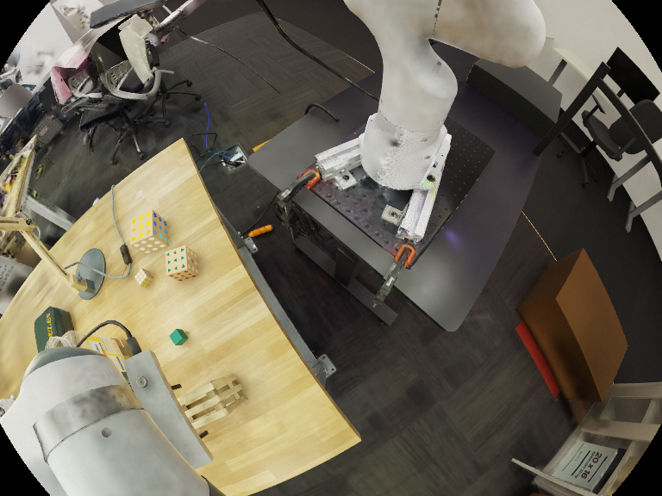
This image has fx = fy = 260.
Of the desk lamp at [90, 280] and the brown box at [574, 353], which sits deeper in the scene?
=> The brown box
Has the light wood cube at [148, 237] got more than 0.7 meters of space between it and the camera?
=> No
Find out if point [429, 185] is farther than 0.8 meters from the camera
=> No
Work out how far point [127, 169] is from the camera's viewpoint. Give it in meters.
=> About 1.504 meters
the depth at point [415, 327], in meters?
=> About 1.159 meters
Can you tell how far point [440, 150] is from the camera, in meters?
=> About 0.500 meters
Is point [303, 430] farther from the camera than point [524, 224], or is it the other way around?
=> Point [524, 224]
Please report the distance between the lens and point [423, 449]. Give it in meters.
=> About 0.939 meters
